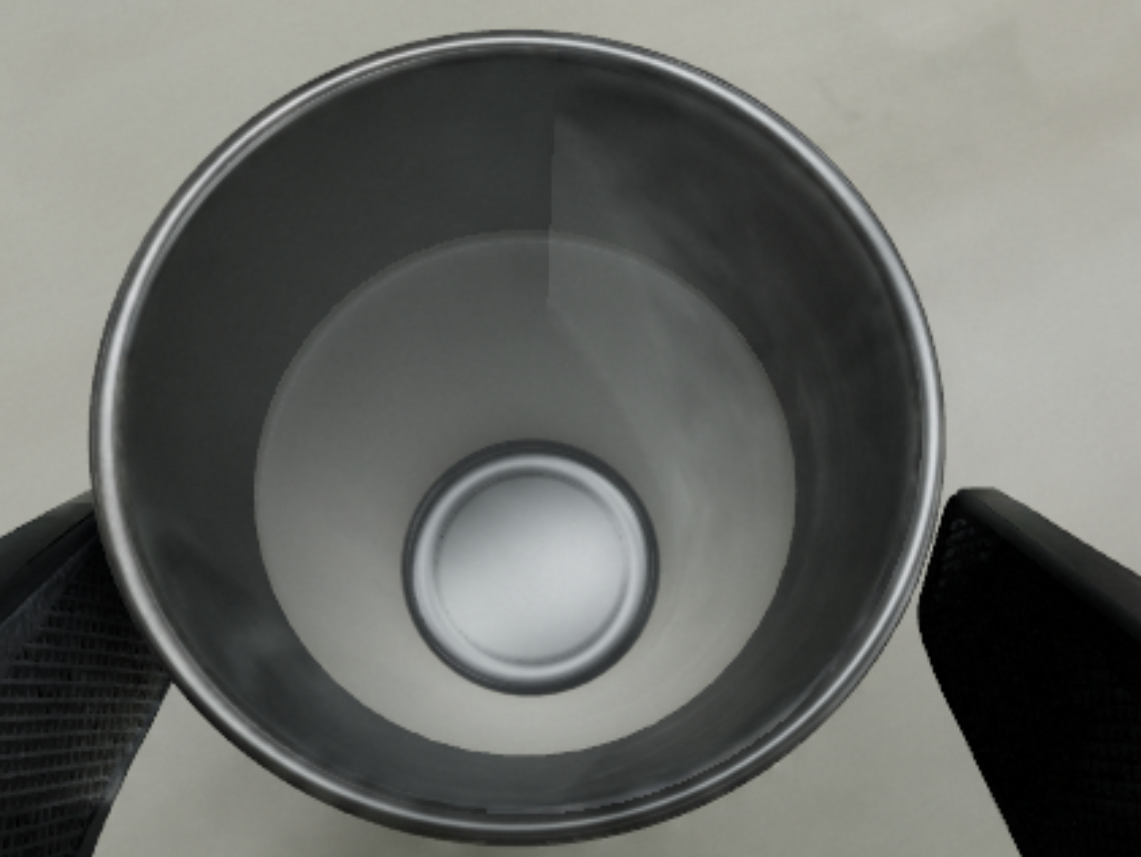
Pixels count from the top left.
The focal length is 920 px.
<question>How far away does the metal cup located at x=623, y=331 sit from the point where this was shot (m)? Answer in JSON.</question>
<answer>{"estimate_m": 0.136}</answer>
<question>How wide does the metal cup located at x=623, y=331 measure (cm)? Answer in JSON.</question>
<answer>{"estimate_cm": 8.7}</answer>
